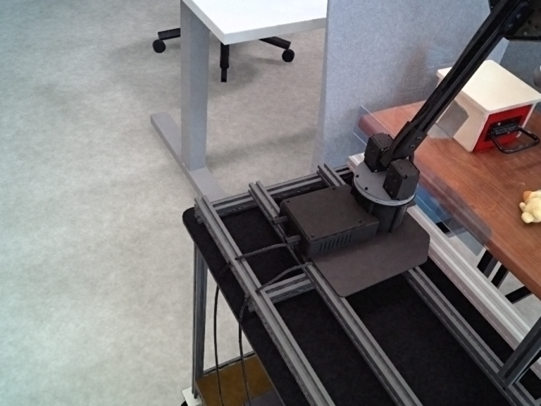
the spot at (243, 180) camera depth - 1.93 m
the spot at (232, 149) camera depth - 2.06 m
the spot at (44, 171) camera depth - 1.86 m
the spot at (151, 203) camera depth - 1.81 m
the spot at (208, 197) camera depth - 1.80 m
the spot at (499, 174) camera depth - 1.02 m
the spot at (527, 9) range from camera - 0.66 m
